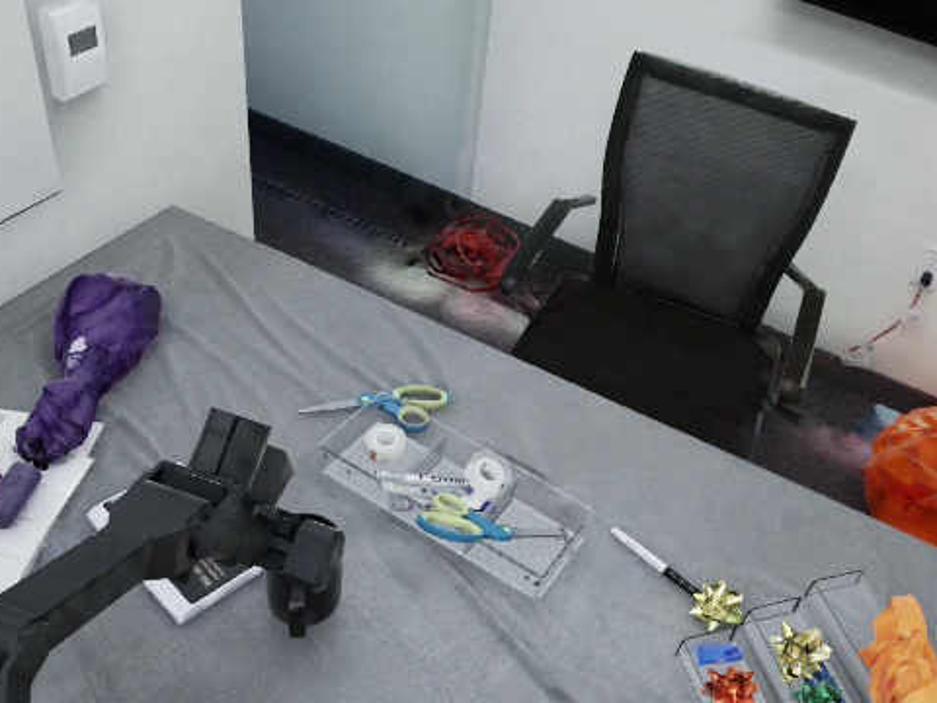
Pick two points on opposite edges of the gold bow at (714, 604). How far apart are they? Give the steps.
Actual size ≈ 6.5 cm
Edge pixels: (691, 610), (743, 599)
Size in pixels = √((743 − 691)² + (610 − 599)²) = 53 px
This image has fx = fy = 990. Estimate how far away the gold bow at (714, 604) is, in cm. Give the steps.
Distance = focal length × actual size / size in pixels = 990 × 6.5 / 53 = 121.4 cm
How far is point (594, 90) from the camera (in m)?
2.548
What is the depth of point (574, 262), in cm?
287.8
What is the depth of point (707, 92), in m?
1.913
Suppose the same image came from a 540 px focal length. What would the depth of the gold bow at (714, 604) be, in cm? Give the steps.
Distance = focal length × actual size / size in pixels = 540 × 6.5 / 53 = 66.2 cm
